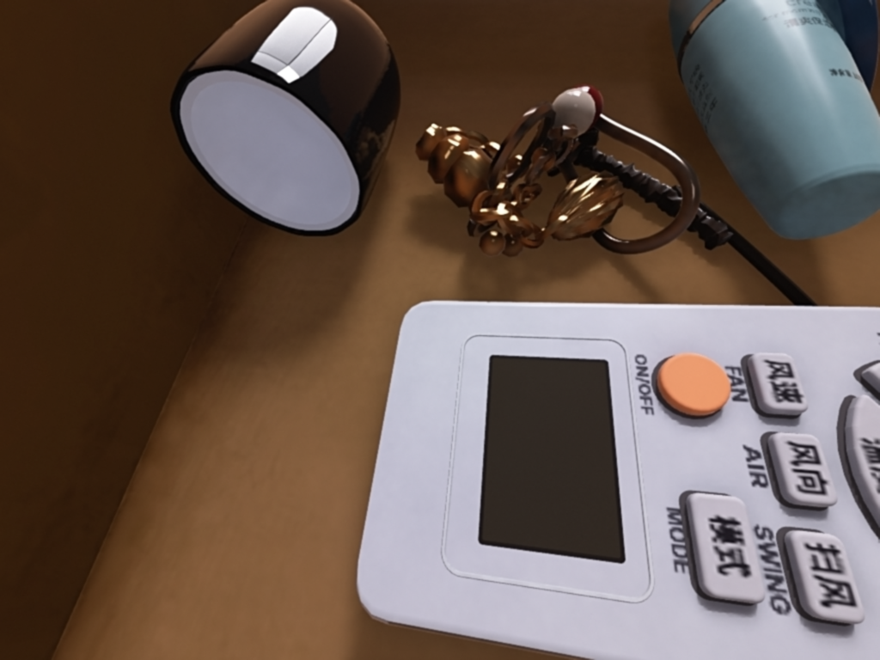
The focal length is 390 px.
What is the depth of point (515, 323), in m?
0.063
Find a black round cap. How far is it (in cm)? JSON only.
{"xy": [312, 78], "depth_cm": 6.3}
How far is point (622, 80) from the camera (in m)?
0.112
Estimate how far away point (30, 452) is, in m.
0.055
